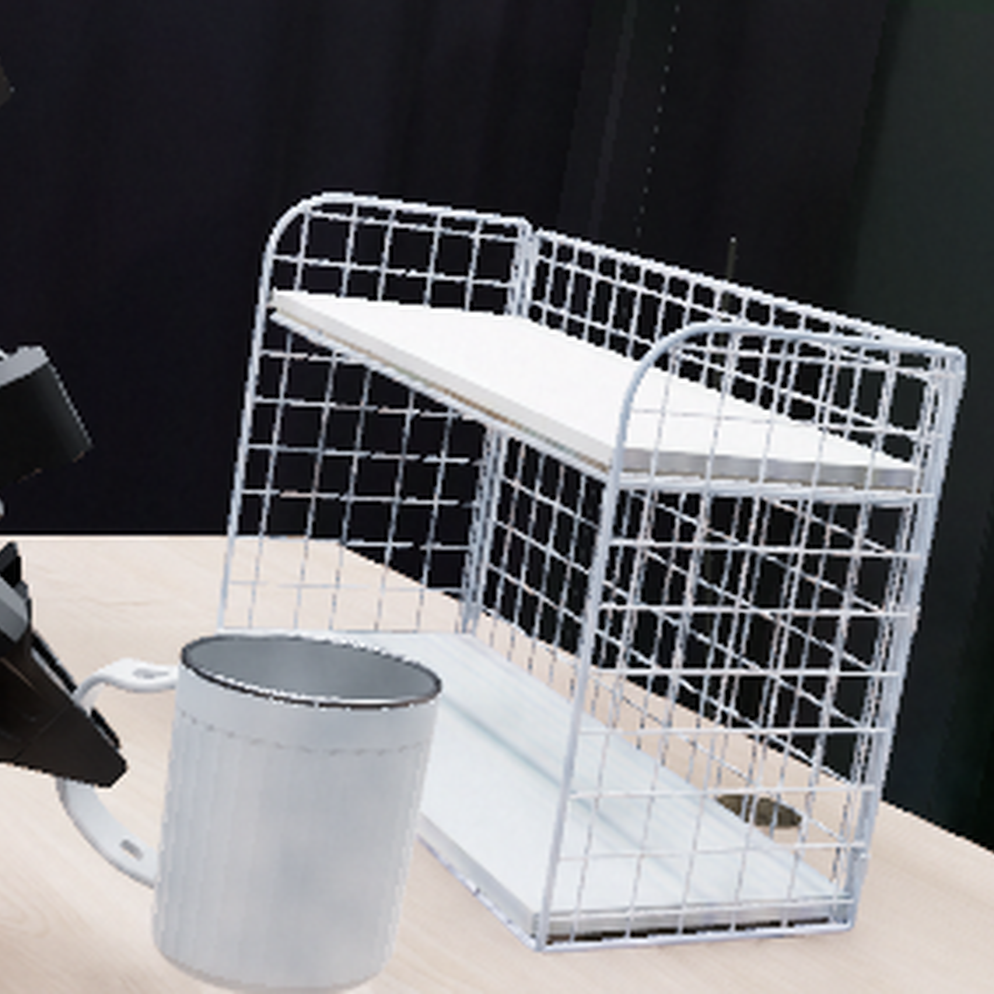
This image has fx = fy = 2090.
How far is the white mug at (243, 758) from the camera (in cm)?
70.4
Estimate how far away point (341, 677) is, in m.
0.721
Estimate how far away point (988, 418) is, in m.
2.448
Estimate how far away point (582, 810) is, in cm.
94.7
